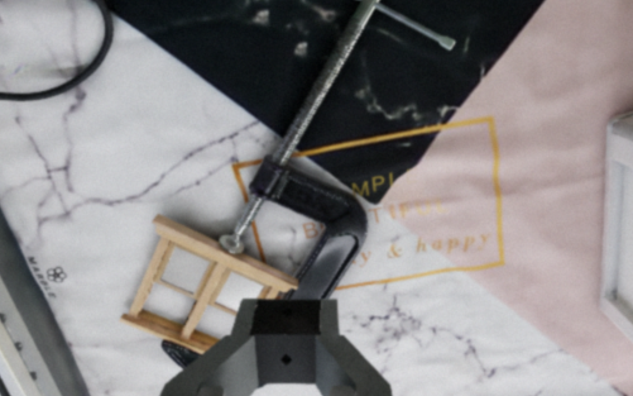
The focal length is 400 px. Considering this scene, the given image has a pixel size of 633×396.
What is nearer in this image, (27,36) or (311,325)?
(311,325)

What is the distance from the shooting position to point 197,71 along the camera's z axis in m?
0.368

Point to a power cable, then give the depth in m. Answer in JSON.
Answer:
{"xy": [86, 74], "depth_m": 0.362}

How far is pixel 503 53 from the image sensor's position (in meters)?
0.356

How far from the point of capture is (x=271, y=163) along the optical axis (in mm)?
375

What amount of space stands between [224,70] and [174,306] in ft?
0.909

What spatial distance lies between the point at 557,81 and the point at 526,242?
169 mm

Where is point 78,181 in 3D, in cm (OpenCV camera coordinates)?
(-24.0, -1.7, 41.3)

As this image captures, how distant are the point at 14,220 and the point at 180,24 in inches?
10.73

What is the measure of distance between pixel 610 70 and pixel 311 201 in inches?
11.98

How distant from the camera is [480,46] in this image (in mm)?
354

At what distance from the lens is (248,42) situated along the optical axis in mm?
357

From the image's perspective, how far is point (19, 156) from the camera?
0.397 metres

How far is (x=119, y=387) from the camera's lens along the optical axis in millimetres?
524

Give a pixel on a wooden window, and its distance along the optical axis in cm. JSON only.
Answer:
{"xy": [200, 268], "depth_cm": 44.2}

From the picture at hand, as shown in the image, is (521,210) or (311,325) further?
(521,210)

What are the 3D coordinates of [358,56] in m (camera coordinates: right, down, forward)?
(0.038, -0.129, 0.360)

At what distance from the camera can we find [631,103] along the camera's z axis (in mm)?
373

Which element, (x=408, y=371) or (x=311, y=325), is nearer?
(x=311, y=325)
